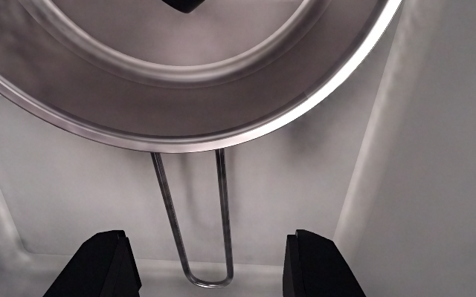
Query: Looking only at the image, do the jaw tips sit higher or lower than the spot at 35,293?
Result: higher
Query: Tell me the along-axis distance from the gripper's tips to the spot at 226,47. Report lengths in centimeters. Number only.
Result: 3.4
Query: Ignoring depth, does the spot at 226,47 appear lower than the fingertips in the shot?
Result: no
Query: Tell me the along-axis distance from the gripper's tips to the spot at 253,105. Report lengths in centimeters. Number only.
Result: 1.3
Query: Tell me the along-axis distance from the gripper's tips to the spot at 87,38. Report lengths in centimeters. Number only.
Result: 3.4
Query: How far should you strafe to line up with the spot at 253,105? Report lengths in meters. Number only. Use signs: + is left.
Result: -0.011
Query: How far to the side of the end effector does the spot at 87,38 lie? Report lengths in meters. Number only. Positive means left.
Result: 0.034
